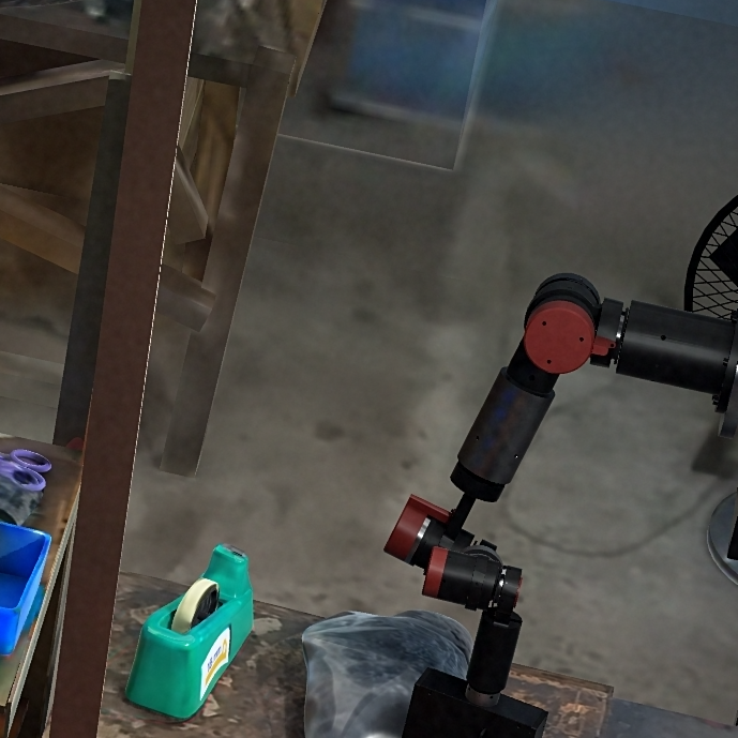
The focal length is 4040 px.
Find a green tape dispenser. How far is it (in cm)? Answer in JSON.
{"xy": [205, 653], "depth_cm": 449.0}
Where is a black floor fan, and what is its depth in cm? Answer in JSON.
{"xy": [728, 262], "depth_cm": 589.7}
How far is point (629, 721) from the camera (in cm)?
459.9
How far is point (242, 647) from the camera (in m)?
4.62
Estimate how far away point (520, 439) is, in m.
4.45
